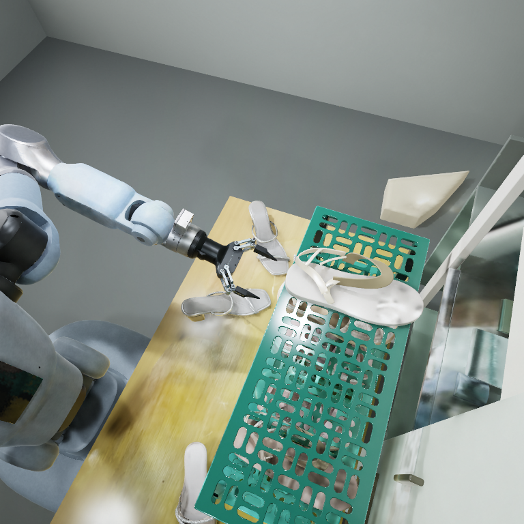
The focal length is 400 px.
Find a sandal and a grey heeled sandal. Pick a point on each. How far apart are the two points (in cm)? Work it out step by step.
Sandal: at (386, 296), depth ~ 74.9 cm
Grey heeled sandal: at (198, 311), depth ~ 116.7 cm
Difference across the image ~ 42.7 cm
Depth difference = 116.7 - 74.9 = 41.8 cm
Straight-line distance = sqrt(difference across the image**2 + depth difference**2) = sqrt(42.7**2 + 41.8**2) = 59.8 cm
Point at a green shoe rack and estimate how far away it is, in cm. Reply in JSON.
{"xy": [229, 471], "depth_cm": 79.6}
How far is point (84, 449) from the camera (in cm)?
112.4
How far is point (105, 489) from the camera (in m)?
1.023
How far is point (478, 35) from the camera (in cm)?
163.5
